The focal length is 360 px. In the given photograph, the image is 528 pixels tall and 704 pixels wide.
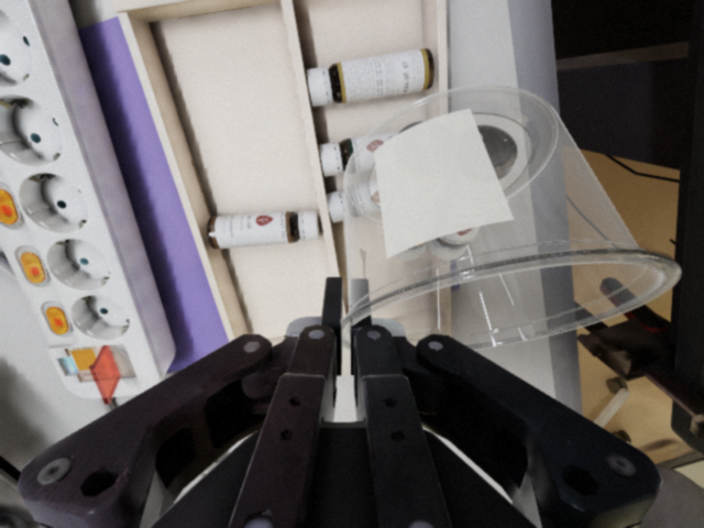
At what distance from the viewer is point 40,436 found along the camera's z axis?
1.164 feet

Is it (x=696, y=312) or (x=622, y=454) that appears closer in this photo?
(x=622, y=454)

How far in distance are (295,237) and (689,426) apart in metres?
0.426

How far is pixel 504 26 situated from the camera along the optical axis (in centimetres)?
23.8

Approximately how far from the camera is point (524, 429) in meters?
0.083

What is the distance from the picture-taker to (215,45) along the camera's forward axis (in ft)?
0.732

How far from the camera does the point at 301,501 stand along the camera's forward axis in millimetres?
62

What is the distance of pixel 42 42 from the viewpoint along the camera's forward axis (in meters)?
0.186

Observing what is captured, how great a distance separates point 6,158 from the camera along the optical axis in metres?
0.207

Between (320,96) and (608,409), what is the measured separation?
1674 millimetres

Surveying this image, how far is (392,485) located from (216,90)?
0.249 metres

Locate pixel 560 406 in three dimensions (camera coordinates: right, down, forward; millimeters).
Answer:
(50, 34, 85)

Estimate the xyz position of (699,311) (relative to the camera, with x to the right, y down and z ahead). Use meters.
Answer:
(0.281, 0.039, 0.289)

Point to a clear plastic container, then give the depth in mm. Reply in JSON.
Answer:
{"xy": [459, 262], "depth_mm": 94}

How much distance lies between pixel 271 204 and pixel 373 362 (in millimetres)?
198

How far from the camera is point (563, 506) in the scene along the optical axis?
6.6cm

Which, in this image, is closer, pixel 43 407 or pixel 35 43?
pixel 35 43

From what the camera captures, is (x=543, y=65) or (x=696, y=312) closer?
(x=543, y=65)
